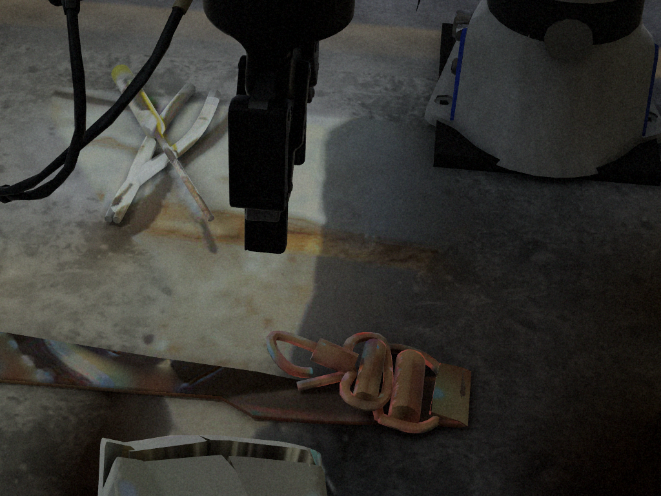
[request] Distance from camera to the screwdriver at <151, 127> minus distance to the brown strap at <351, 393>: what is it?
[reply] The depth gap between the brown strap at <351, 393> and the farther screwdriver at <151, 127> is 219 mm.
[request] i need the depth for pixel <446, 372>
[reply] From the look of it, pixel <446, 372> is 829 mm from the camera.
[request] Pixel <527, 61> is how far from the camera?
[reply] The distance from the camera to pixel <527, 61> is 962 mm.
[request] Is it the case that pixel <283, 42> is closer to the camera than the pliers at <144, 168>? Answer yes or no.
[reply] Yes
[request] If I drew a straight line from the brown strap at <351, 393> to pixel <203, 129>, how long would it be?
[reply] The distance from the brown strap at <351, 393> to pixel <203, 129> is 321 mm.
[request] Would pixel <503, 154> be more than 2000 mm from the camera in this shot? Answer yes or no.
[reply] No
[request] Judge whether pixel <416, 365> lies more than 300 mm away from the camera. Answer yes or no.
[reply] Yes
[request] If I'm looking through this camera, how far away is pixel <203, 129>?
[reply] Relative to the camera, pixel <203, 129> sits at a depth of 1031 mm.
